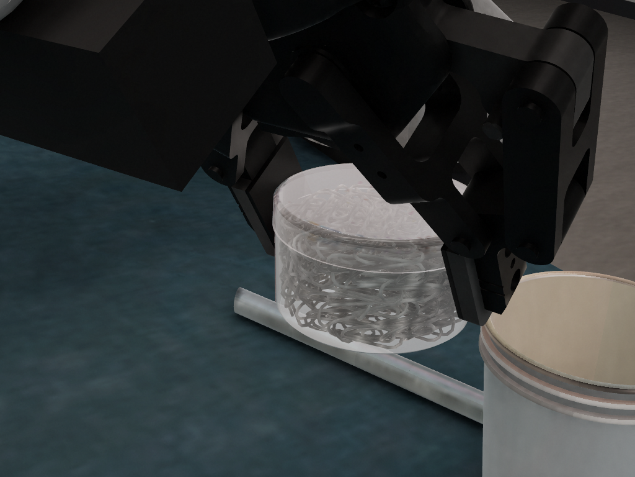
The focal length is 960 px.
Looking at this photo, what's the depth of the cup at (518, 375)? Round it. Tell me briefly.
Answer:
About 29 centimetres from the camera.
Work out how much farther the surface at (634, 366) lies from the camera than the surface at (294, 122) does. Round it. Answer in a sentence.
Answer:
The surface at (634, 366) is 11 centimetres farther back.
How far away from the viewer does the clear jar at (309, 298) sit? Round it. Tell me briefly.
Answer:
Around 26 centimetres.
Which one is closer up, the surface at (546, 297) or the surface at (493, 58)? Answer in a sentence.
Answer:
It's the surface at (493, 58).
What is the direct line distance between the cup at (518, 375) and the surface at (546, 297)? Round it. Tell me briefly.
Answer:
Around 6 centimetres, point to point.
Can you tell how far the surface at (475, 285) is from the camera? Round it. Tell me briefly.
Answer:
About 25 centimetres.
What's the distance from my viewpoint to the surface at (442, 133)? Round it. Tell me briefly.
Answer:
Estimated at 22 centimetres.
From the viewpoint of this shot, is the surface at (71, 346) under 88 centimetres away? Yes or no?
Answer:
yes
